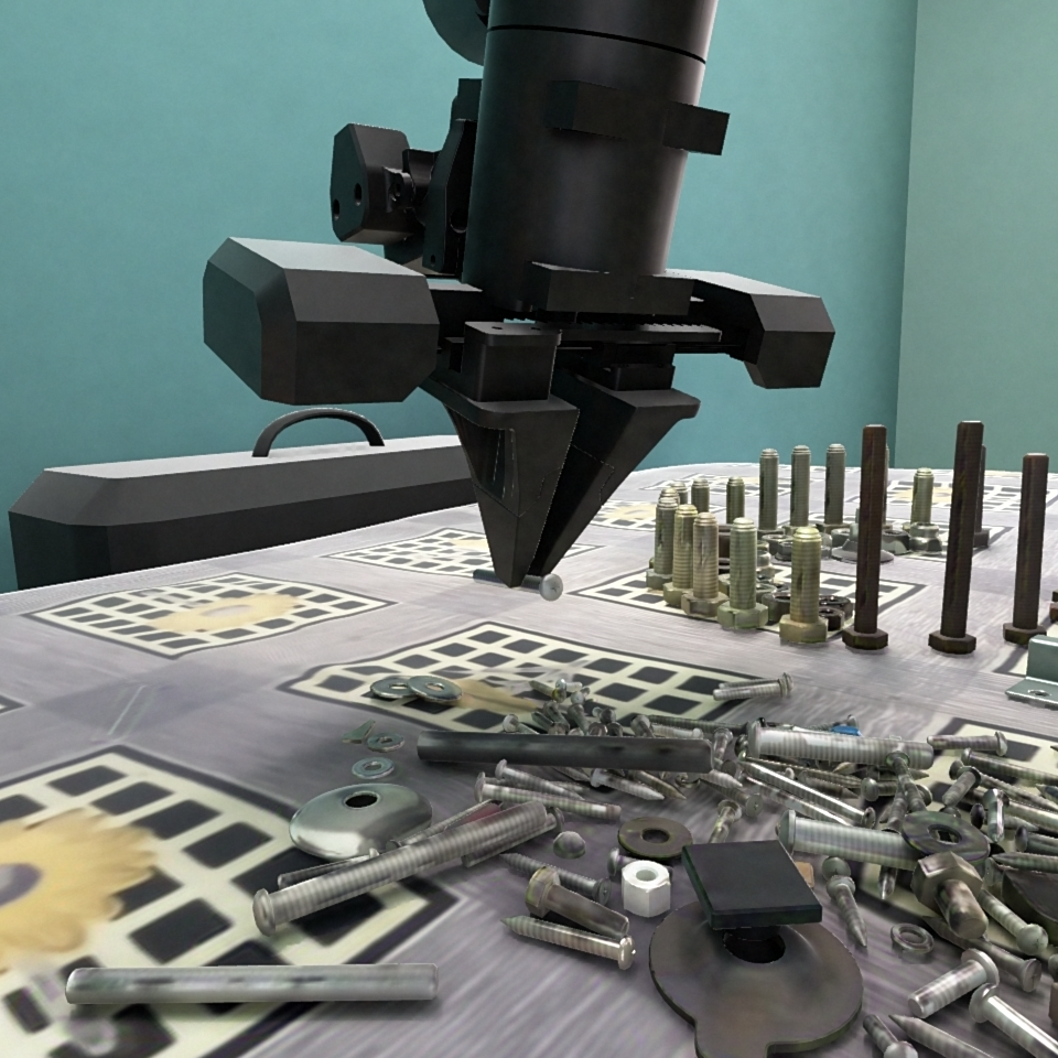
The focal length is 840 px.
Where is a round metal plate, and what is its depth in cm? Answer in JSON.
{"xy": [698, 965], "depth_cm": 13.9}
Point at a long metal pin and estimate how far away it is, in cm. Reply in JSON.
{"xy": [83, 981], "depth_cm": 13.7}
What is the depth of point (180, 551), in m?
0.605
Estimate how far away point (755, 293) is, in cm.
25.4
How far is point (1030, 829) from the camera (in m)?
0.182
